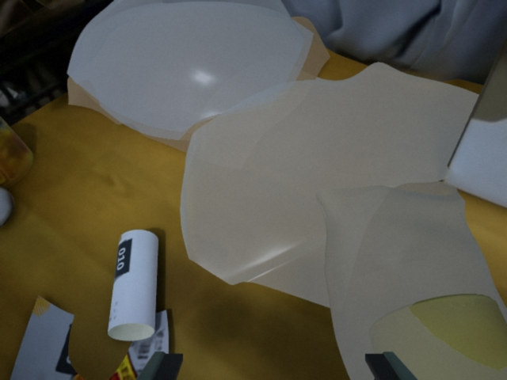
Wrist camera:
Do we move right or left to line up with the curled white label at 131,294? left
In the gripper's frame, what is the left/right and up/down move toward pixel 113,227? left 14.1 cm; up 2.5 cm
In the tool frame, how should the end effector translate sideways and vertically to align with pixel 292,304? right 2.2 cm; down 2.2 cm
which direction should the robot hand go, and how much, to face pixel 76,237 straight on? left 17.6 cm; up 1.6 cm
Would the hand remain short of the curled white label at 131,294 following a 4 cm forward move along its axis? yep
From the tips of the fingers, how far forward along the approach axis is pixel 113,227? around 18.8 cm
